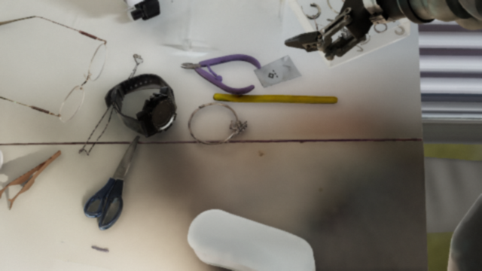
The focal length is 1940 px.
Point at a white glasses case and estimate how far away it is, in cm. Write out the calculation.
Position in the image: (230, 233)
Edge pixels: (189, 230), (314, 262)
Apparent size = √((314 − 189)² + (262 − 230)²) = 129 px
Real size ≈ 15.9 cm
Depth = focal length × real size / apparent size = 1940 × 15.9 / 129 = 239.1 cm
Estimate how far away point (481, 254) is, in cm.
186.5
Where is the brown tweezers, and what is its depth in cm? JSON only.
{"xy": [24, 177], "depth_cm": 246.8}
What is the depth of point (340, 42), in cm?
233.0
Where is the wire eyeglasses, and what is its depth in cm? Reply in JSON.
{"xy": [99, 60], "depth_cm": 254.6}
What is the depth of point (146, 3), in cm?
259.1
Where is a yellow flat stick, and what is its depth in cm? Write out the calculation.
Position in the image: (318, 98)
Edge pixels: (213, 97), (337, 100)
Apparent size = √((337 − 213)² + (100 − 97)²) = 124 px
Real size ≈ 16.2 cm
Depth = focal length × real size / apparent size = 1940 × 16.2 / 124 = 253.5 cm
